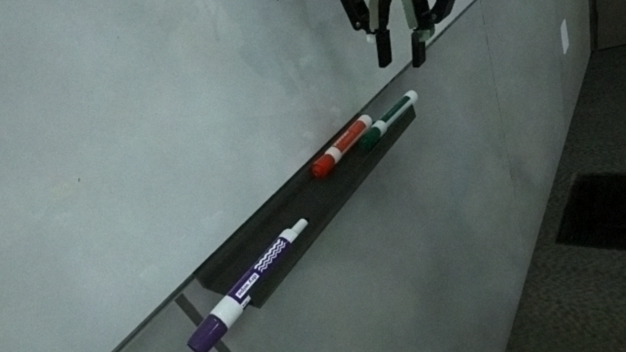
point (x=214, y=314)-to-red marker at (x=355, y=136) depth gap (centimeters) ... 19.5
point (x=53, y=248)-to-pen at (x=396, y=113) depth gap (centimeters) ... 20.6
point (x=262, y=93)-to-point (x=615, y=251) depth gap (centimeters) ... 78.0
point (x=460, y=78)-to-point (x=495, y=33) depth gap (centimeters) ... 18.1
camera depth of point (x=538, y=326) (centimeters) ... 102.7
Distance (the pen at (x=396, y=113), the red marker at (x=355, y=136)) (centimeters) ... 5.7
est. distance point (x=615, y=251) to point (x=460, y=78) (centimeters) ... 89.8
